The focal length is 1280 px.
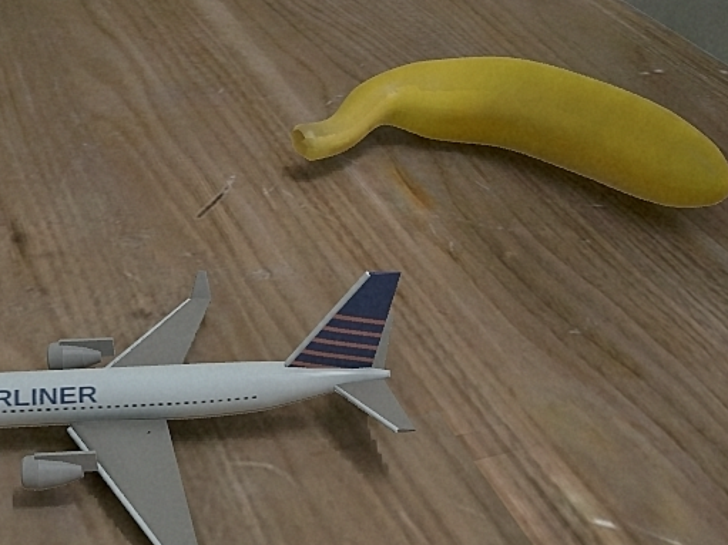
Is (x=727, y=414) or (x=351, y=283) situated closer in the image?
(x=727, y=414)

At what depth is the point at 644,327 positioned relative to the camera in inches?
16.74

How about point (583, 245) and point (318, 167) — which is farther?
point (318, 167)

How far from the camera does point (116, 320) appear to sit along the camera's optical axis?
1.400 feet

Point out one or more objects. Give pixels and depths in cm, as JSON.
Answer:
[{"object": "yellow banana", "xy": [643, 162], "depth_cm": 47.9}, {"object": "white toy airplane", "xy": [113, 397], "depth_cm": 35.7}]

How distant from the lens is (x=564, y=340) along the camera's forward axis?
1.373 ft

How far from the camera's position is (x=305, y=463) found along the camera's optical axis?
1.192ft

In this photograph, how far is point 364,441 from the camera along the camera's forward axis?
372 mm

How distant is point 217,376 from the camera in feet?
1.18

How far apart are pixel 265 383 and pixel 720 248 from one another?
198 millimetres

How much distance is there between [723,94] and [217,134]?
237mm

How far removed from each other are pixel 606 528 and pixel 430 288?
0.425ft

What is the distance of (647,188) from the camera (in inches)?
19.02

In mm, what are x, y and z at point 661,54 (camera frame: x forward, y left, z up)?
(642, -149, 109)

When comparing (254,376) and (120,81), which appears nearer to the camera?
(254,376)

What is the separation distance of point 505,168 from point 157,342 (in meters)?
0.19

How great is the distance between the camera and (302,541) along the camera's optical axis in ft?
1.10

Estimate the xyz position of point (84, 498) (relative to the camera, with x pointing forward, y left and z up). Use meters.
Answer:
(0.350, 0.076, -0.062)
